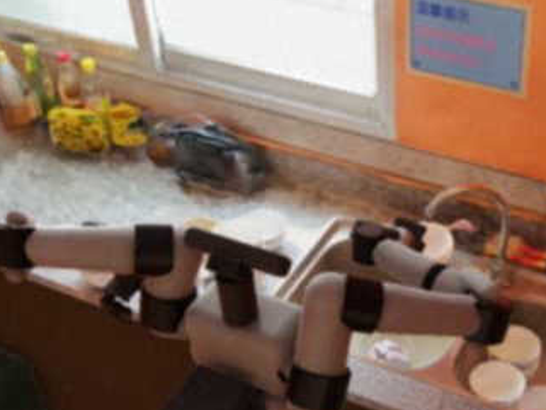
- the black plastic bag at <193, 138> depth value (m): 2.63
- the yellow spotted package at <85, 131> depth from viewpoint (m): 2.83
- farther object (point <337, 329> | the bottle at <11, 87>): bottle at <11, 87>
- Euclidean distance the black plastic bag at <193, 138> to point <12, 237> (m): 1.04
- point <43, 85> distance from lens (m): 2.92
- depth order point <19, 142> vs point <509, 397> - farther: point <19, 142>
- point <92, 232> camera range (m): 1.65
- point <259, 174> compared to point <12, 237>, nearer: point <12, 237>
